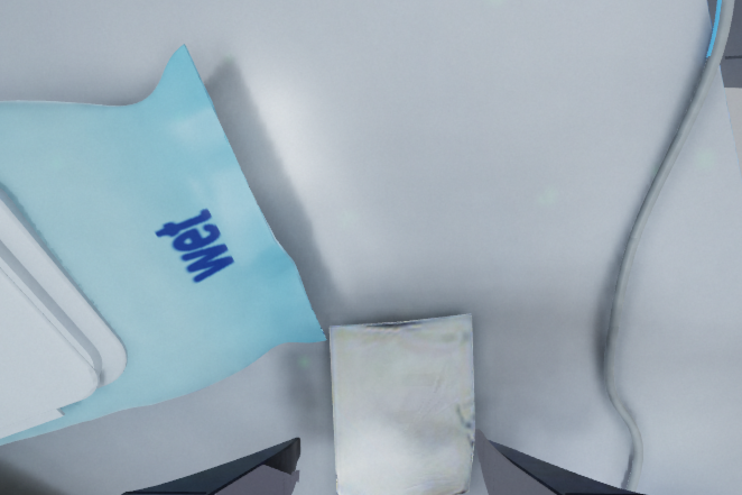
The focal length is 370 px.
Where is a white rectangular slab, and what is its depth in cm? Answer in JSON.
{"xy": [430, 395], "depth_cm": 18.5}
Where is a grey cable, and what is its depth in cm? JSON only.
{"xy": [711, 63], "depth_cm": 13.5}
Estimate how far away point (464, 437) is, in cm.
19.4
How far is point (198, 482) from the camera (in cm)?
11.7
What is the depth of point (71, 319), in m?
0.12
